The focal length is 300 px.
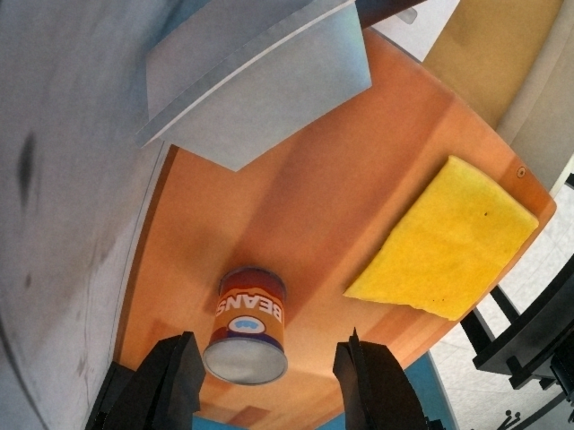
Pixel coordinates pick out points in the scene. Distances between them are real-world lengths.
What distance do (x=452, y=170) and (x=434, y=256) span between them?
0.06 m

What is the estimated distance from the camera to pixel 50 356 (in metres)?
0.07

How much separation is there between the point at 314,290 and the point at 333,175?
80mm

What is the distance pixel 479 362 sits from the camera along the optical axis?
316mm

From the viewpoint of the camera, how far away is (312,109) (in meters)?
0.06

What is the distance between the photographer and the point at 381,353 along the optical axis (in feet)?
0.27

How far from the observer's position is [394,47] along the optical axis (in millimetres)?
122

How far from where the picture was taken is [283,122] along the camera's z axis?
63mm

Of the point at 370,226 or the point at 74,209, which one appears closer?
the point at 74,209

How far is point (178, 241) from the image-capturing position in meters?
0.17

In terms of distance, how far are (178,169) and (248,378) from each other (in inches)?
4.77

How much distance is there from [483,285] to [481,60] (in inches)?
8.08

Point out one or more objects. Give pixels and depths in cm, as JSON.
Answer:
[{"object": "yellow cloth", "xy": [442, 243], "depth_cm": 16.8}]

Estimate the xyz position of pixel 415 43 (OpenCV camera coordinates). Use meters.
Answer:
(0.063, -0.084, 0.120)

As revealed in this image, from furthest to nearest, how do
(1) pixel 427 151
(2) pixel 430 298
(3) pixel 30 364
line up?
(2) pixel 430 298, (1) pixel 427 151, (3) pixel 30 364

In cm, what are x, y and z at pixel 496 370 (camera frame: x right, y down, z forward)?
(31.1, 23.1, 32.3)

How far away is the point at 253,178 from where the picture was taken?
154mm

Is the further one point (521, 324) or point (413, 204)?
point (521, 324)
